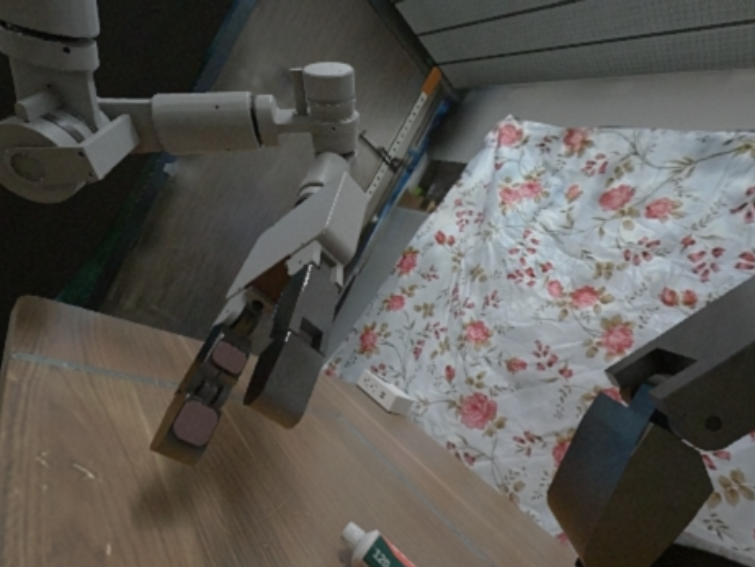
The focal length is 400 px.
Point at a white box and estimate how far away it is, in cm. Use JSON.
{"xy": [378, 391], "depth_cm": 96.0}
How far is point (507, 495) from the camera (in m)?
0.78
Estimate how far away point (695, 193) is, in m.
0.77
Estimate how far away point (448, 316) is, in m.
1.04
